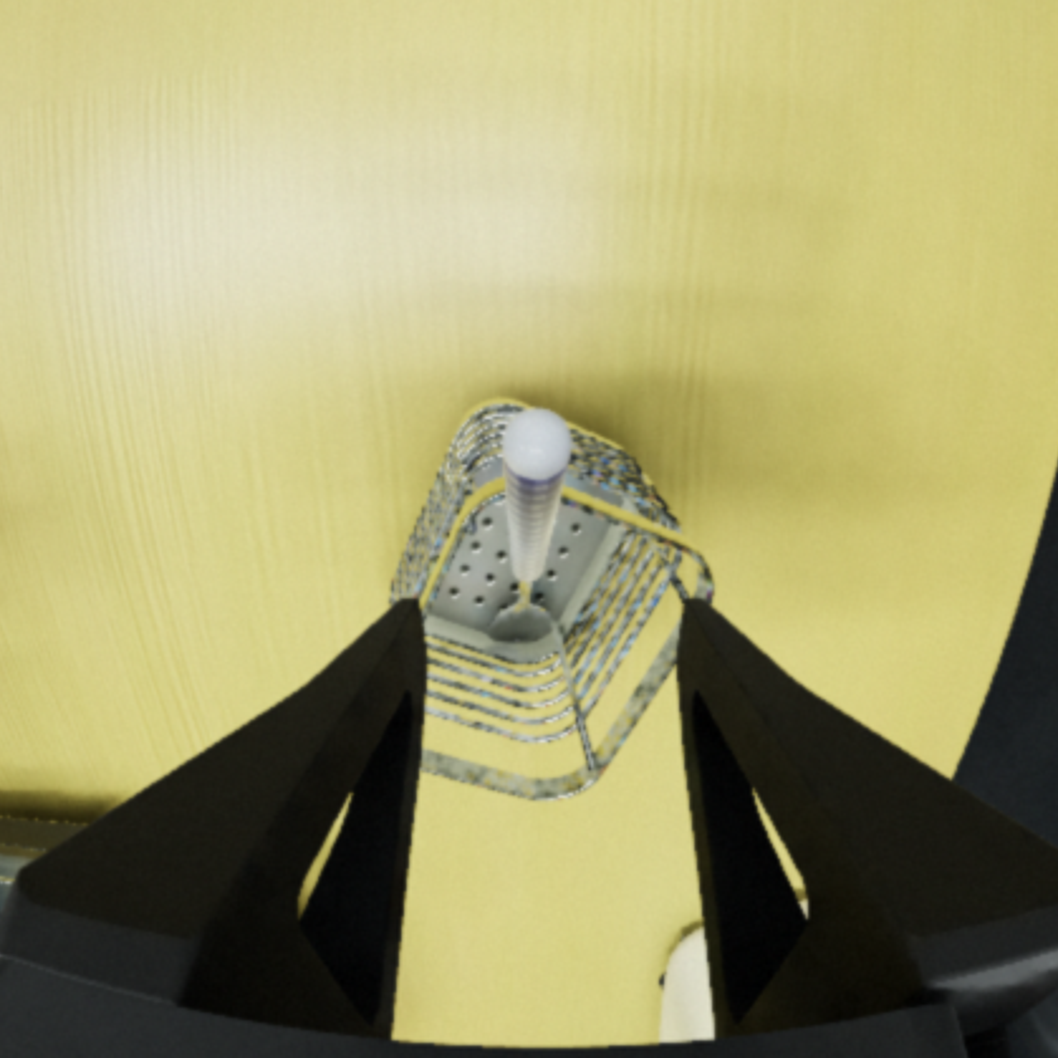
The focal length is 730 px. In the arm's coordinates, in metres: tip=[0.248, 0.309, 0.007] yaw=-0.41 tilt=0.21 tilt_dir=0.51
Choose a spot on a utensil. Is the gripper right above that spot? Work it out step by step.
Utensil: at (534, 450)
Where the gripper would land: (524, 513)
Error right in the picture ~ 0.001 m
Error up in the picture ~ 0.021 m
Picture right, in the arm's axes = (cos(yaw), sin(yaw)) = (cos(-0.41), sin(-0.41)) = (0.917, -0.399)
Picture up, in the arm's axes = (-sin(yaw), cos(yaw)) = (0.399, 0.917)
Move = error right * picture right + error up * picture up = 0.001 * (0.917, -0.399) + 0.021 * (0.399, 0.917) = (0.009, 0.019) m
Target = tip + move = (0.248, 0.309) + (0.009, 0.019) = (0.257, 0.328) m
Distance to move = sqrt(0.009**2 + 0.019**2) = 0.021 m
Lined up (within 0.02 m)? 0.021 >= 0.02, so no
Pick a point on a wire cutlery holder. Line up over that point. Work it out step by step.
Wire cutlery holder: at (475, 574)
Where the gripper would land: (524, 513)
Error right in the picture ~ -0.010 m
Error up in the picture ~ -0.077 m
Picture right, in the arm's axes = (cos(yaw), sin(yaw)) = (cos(-0.41), sin(-0.41)) = (0.917, -0.399)
Picture up, in the arm's axes = (-sin(yaw), cos(yaw)) = (0.399, 0.917)
Move = error right * picture right + error up * picture up = -0.010 * (0.917, -0.399) + (-0.077) * (0.399, 0.917) = (-0.040, -0.067) m
Target = tip + move = (0.248, 0.309) + (-0.040, -0.067) = (0.208, 0.242) m
Distance to move = sqrt((-0.040)**2 + (-0.067)**2) = 0.078 m
Already lined up (within 0.02 m)? 0.078 >= 0.02, so no
